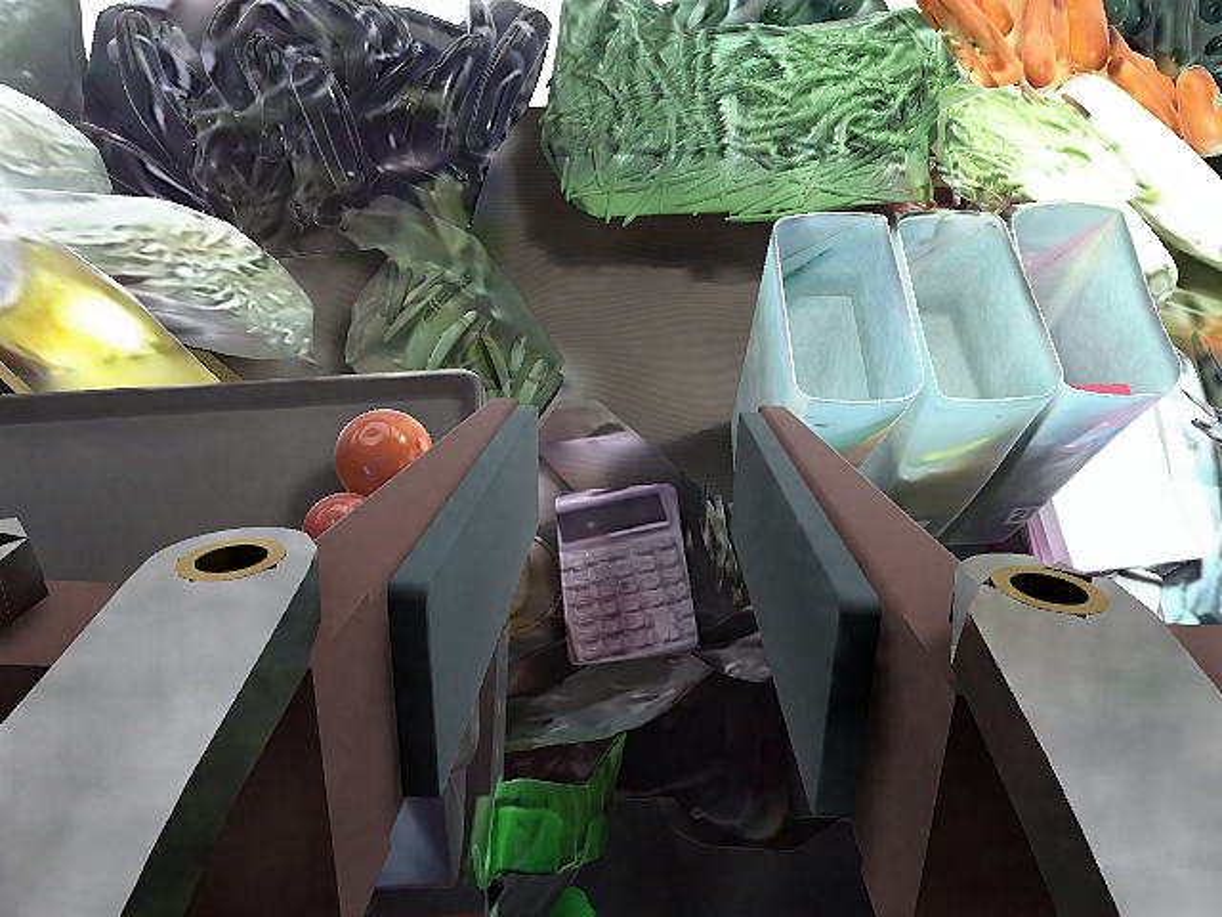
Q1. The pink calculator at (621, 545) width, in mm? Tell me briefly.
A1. My estimate is 110 millimeters.

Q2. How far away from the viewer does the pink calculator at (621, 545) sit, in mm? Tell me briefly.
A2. I'd estimate 639 millimeters.

